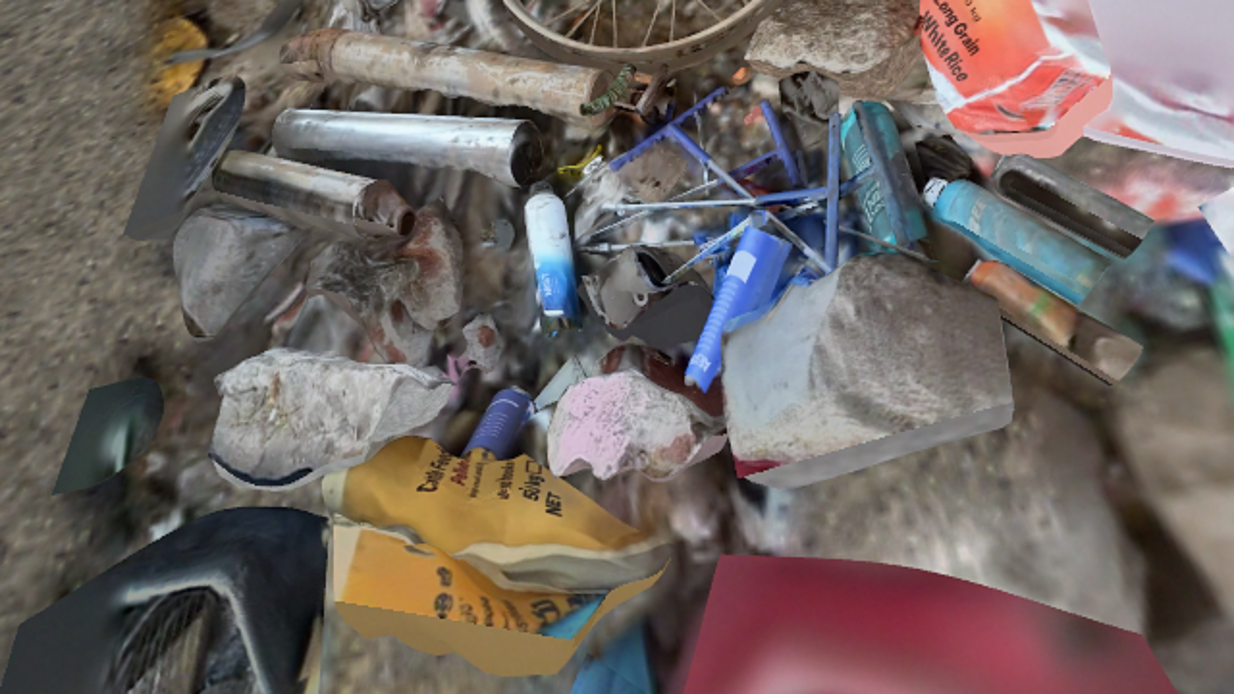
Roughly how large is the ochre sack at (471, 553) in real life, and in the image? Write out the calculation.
True span ≈ 34.8 cm
Edges: (327, 512), (628, 599)
Span in the image = sqrt((628 - 327)^2 + (599 - 512)^2) = 313 px
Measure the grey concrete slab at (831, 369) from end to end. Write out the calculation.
True span ≈ 30.0 cm
Edges: (723, 402), (1000, 320)
Span in the image = sqrt((1000 - 723)^2 + (402 - 320)^2) = 289 px
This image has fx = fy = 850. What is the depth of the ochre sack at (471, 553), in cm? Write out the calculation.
Distance = focal length * true span / span in the image = 850 * 34.8 / 313 = 94.5 cm
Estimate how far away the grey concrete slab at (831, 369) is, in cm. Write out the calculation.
Distance = focal length * true span / span in the image = 850 * 30.0 / 289 = 88.2 cm
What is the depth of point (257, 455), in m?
1.081
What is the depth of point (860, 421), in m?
0.881
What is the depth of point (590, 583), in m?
0.928
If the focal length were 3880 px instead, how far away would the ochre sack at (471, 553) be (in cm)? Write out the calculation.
Distance = focal length * true span / span in the image = 3880 * 34.8 / 313 = 431.4 cm
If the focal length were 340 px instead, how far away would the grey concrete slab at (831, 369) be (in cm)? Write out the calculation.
Distance = focal length * true span / span in the image = 340 * 30.0 / 289 = 35.3 cm
